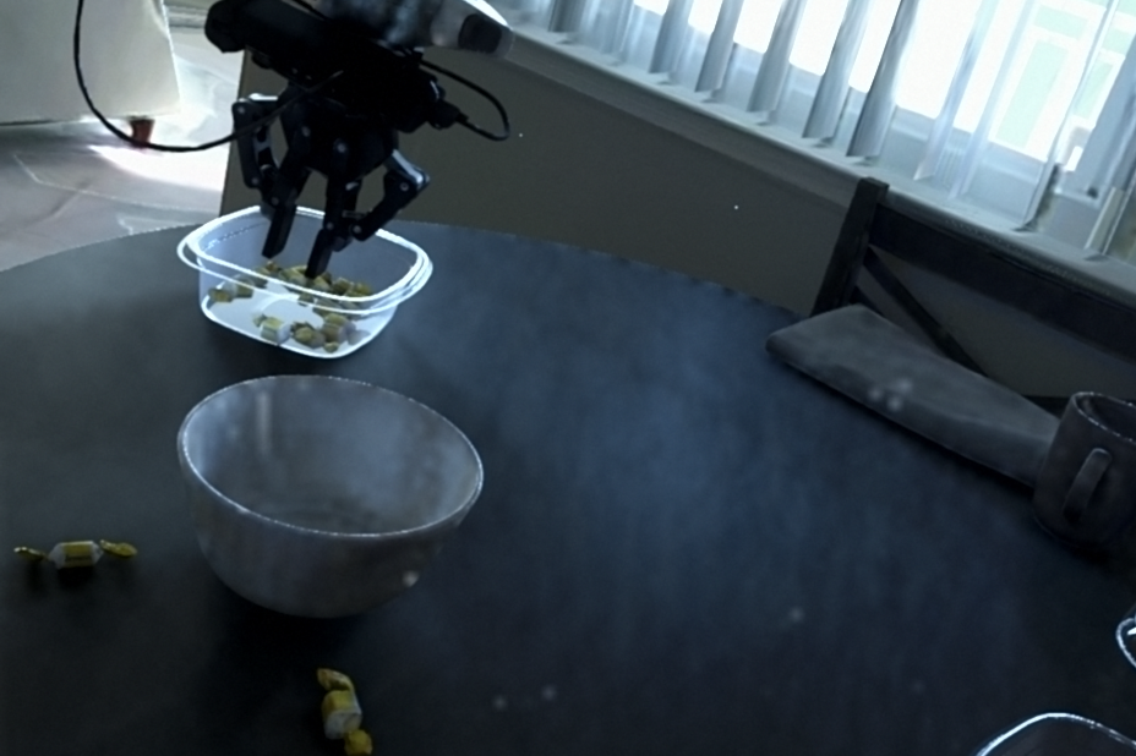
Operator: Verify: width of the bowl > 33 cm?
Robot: no
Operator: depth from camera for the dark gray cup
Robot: 91.4 cm
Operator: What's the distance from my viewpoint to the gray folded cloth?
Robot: 114.9 cm
